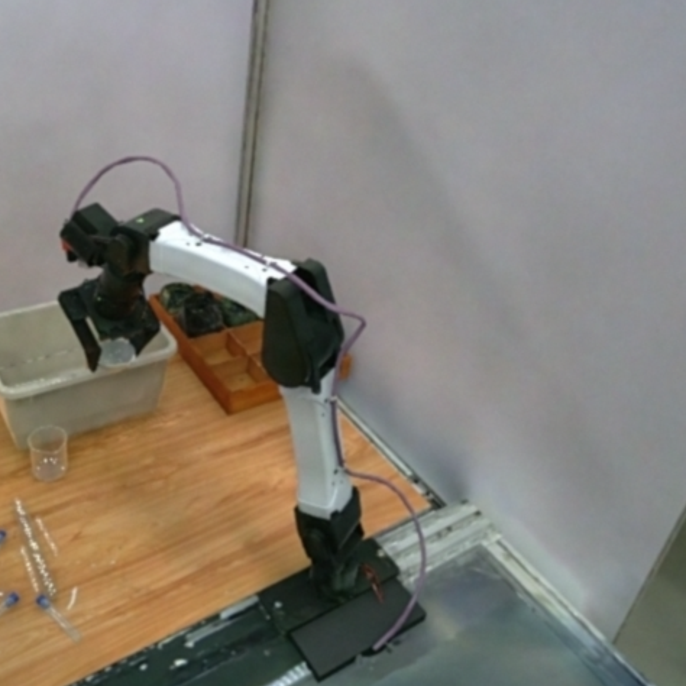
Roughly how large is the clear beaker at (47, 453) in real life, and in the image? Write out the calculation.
Physical span ~ 8.2 cm
Endpoints: (46, 427), (49, 481)
Span in pixels = sqrt((49 - 46)**2 + (481 - 427)**2) = 54 px
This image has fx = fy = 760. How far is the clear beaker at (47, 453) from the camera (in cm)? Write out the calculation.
Depth = focal length * physical span / span in pixels = 760 * 8.2 / 54 = 115.4 cm
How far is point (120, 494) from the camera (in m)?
1.165
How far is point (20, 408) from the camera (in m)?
1.146
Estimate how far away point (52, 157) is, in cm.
135.7
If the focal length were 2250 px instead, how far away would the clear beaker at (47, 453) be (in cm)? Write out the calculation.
Depth = focal length * physical span / span in pixels = 2250 * 8.2 / 54 = 341.7 cm
